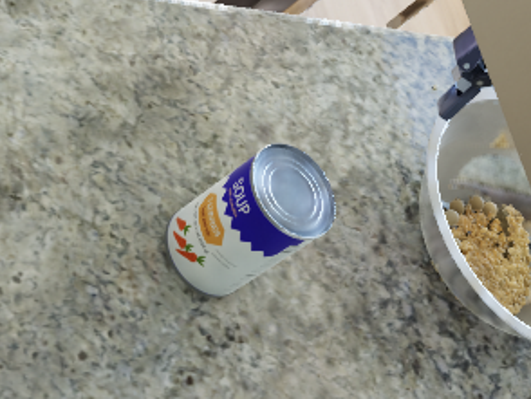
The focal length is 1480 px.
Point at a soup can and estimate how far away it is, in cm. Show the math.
Location: (208, 251)
Opposite edges: (174, 270), (322, 171)
Size in the image = √((322 - 174)² + (270 - 171)²) = 178 px
Real size ≈ 13.4 cm
Depth = focal length × real size / size in the image = 1480 × 13.4 / 178 = 111.4 cm
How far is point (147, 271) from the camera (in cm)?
109.5
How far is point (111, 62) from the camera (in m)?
1.182
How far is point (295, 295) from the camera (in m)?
1.168
